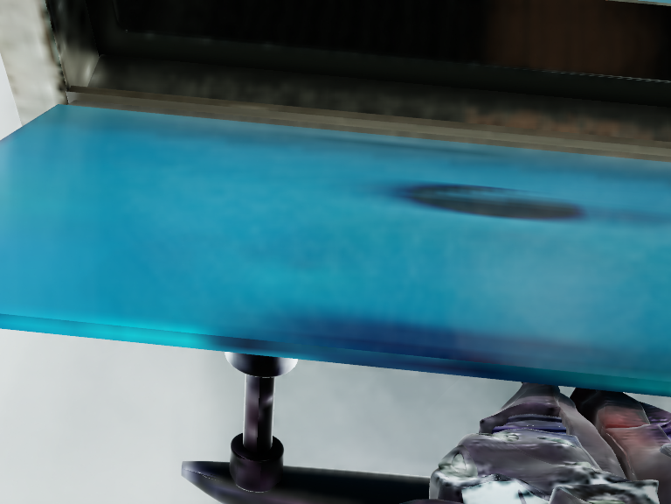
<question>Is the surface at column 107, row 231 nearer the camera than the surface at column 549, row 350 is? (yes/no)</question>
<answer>no</answer>
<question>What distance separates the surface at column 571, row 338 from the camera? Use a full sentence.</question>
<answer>Relative to the camera, the surface at column 571, row 338 sits at a depth of 179 mm.</answer>
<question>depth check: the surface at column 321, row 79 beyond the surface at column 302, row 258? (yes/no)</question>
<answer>yes</answer>
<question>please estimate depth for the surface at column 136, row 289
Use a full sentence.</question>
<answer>Looking through the camera, the surface at column 136, row 289 is about 186 mm away.</answer>
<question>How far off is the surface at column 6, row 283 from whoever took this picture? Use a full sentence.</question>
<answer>In this image, the depth of the surface at column 6, row 283 is roughly 185 mm.</answer>
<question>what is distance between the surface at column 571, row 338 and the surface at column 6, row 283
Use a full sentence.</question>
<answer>The distance from the surface at column 571, row 338 to the surface at column 6, row 283 is 104 mm.</answer>
